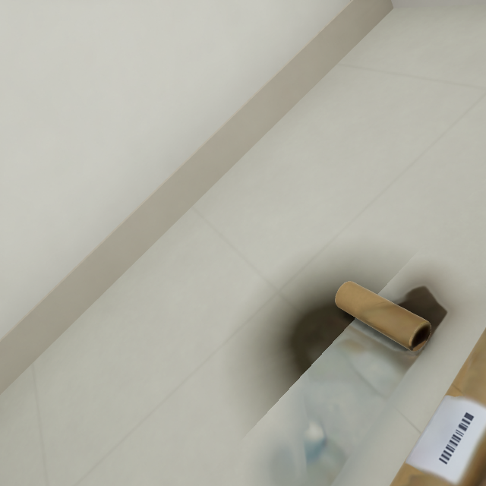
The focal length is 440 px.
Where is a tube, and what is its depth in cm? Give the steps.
Pixel: (398, 329)
Endpoints: (339, 287), (426, 340)
Size in the image = √((426 − 339)² + (340 − 287)²) = 102 px
Real size ≈ 15.1 cm
Depth = focal length × real size / size in the image = 440 × 15.1 / 102 = 65.1 cm
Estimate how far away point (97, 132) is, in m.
1.041
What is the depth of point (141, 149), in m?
1.110
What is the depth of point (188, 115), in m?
1.136
